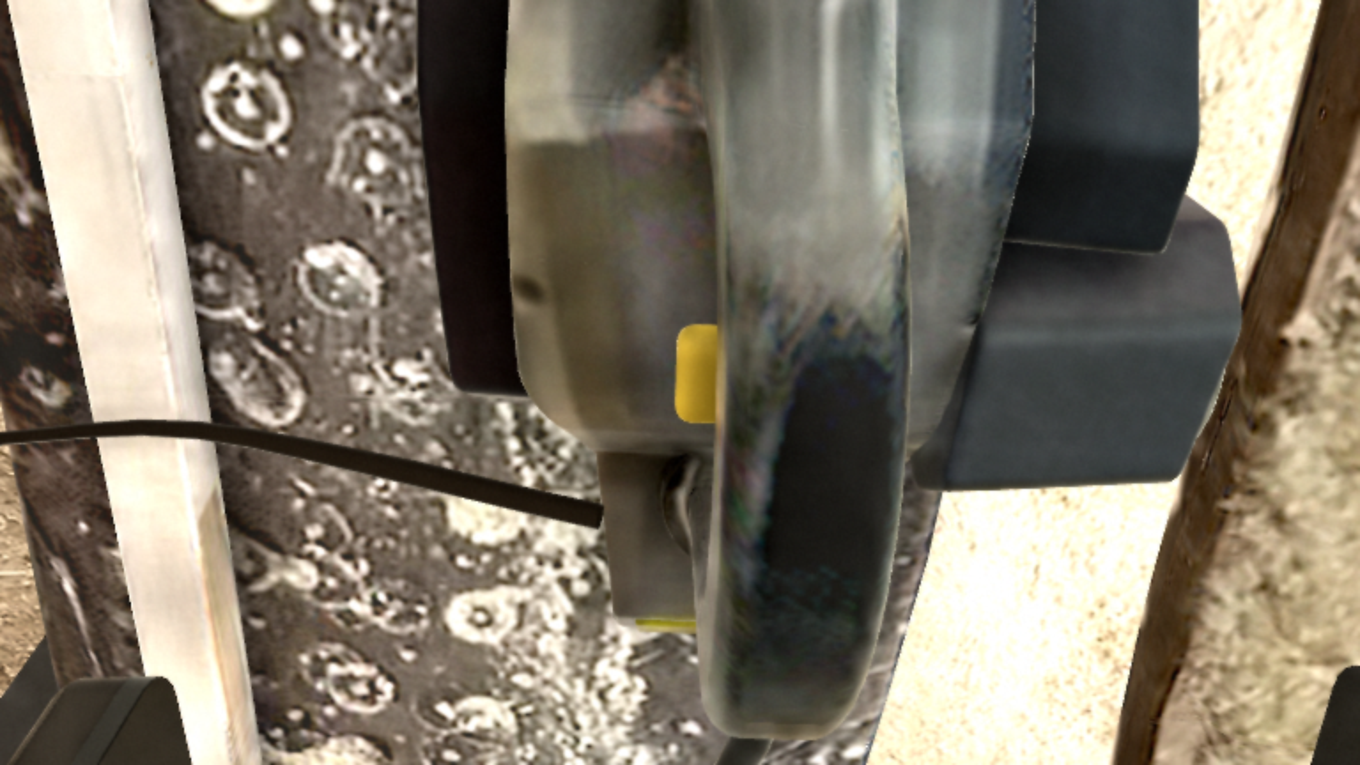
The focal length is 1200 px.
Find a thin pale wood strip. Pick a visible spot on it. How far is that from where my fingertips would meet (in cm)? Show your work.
Where the fingertips would meet: pixel (743, 655), depth ≈ 10.6 cm
Thin pale wood strip: pixel (73, 59), depth ≈ 28.8 cm
Ahead = object depth - fingertip depth = 28.8 - 10.6 = 18.2 cm
Right of the fingertips ≈ -15.1 cm
Down from the fingertips ≈ -10.2 cm
Straight-line distance = sqrt(ahead^2 + right^2 + down^2) = sqrt(18.2^2 + (-15.1)^2 + (-10.2)^2) = 25.8 cm
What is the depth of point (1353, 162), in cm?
33.0
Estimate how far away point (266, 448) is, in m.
0.307
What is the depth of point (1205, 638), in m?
0.410
